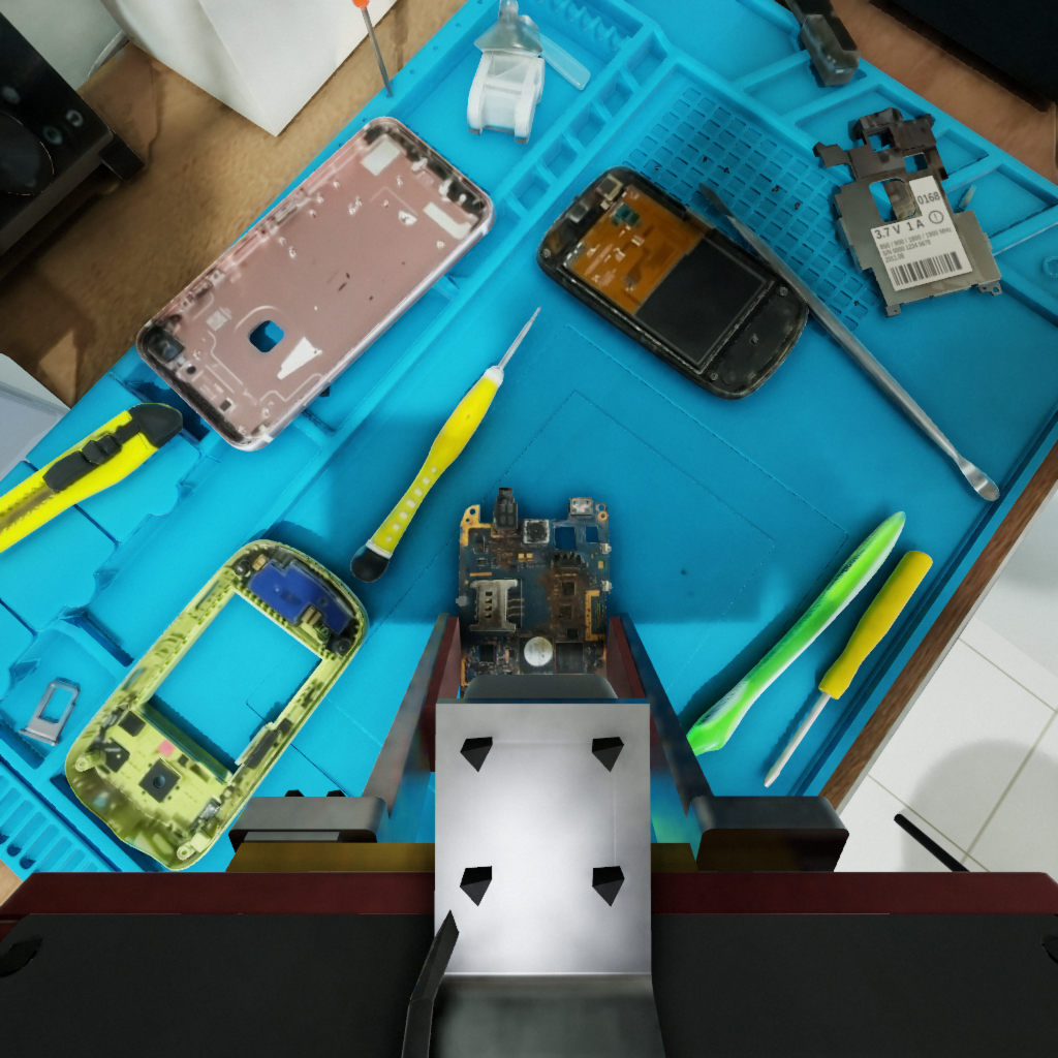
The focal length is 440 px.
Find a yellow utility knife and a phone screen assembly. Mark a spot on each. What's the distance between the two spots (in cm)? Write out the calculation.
Yellow utility knife: pixel (121, 435), depth ≈ 16.0 cm
Phone screen assembly: pixel (638, 245), depth ≈ 18.1 cm
Gap in the image plane ≈ 20.9 cm
Depth gap = 18.1 - 16.0 = 2.1 cm
Straight-line distance = √(gap in the image plane² + depth gap²) = √(20.9² + 2.1²) = 21.0 cm
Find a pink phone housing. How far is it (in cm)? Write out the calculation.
Location: (395, 190)
Edges: (187, 403), (442, 157)
Apparent size = √((442 - 187)² + (403 - 157)²) = 354 px
Real size ≈ 14.1 cm
Depth = focal length · real size / apparent size = 440 · 14.1 / 354 = 17.5 cm
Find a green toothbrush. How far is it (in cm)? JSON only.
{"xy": [827, 611], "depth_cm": 15.7}
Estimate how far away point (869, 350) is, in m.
0.181
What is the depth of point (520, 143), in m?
0.190
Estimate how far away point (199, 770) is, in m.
0.158
